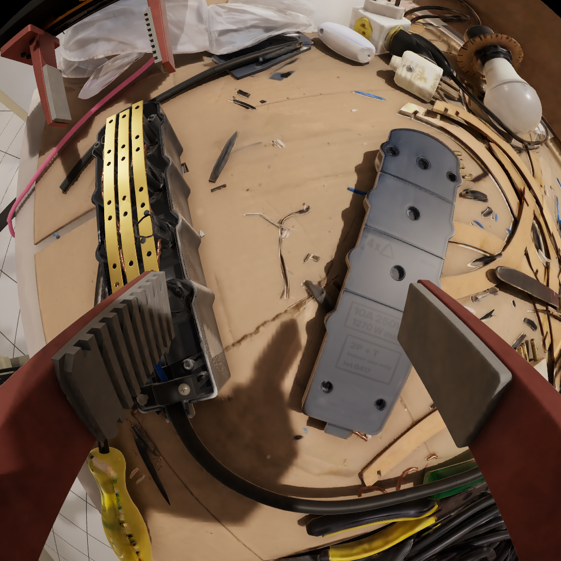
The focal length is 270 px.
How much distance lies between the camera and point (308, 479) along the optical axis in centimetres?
13.3

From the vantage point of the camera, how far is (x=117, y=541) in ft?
0.312

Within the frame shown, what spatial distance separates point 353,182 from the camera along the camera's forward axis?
0.513 ft

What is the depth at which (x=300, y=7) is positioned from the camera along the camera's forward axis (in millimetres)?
156

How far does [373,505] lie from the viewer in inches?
4.23

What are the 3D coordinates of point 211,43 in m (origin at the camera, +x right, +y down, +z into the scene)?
(-0.058, -0.200, 0.163)

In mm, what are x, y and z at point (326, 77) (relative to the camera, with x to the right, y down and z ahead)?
(34, -158, 169)

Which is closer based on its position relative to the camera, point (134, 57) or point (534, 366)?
point (534, 366)

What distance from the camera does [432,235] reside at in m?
0.125

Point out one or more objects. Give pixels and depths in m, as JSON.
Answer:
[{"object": "long curved tan strip", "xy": [518, 163], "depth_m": 0.152}, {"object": "dark grey housing cover", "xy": [356, 328], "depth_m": 0.124}, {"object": "brass contact strips", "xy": [109, 142], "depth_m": 0.119}, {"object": "yellow handled screwdriver", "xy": [117, 518], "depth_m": 0.103}, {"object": "white led bulb", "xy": [523, 104], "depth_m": 0.120}]

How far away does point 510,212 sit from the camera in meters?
0.155

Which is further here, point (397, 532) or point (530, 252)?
point (530, 252)

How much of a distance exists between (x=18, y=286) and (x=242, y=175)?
20.9 cm

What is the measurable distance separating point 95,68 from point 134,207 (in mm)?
194

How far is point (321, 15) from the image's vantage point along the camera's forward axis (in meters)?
0.162

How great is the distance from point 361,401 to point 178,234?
0.387 feet

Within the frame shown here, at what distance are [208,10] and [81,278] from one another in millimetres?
227

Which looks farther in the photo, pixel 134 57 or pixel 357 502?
pixel 134 57
